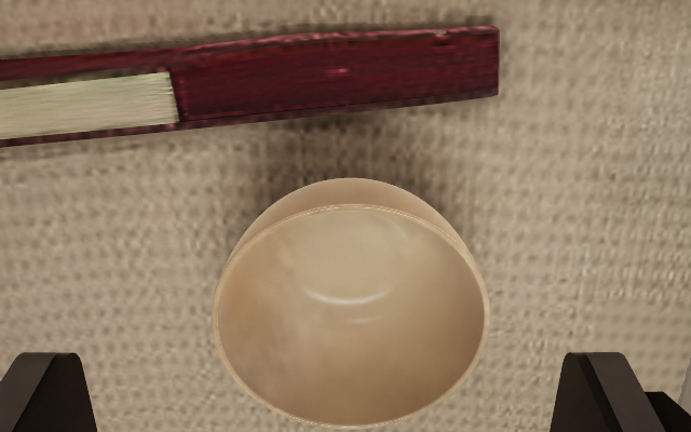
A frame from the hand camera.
Where do I need to move, side to side and up and down, to be pointing at the spot at pixel (686,15)? Measure in cm. Reply in plain English.
To point right at the spot at pixel (686,15), I need to shift 14.7 cm to the right and 0.3 cm up.
How much left-right adjustment before the fingers are lined up with the beige bowl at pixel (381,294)? Measure in cm. Reply in plain English.
The side offset from the fingertips to the beige bowl works out to 2.1 cm to the right.
does the spot at pixel (58,104) fall within 41 cm of gripper tips
yes
So how far away from us is the beige bowl in this picture? Measure in cm. Reply in plain English.
The camera is separated from the beige bowl by 35.5 cm.
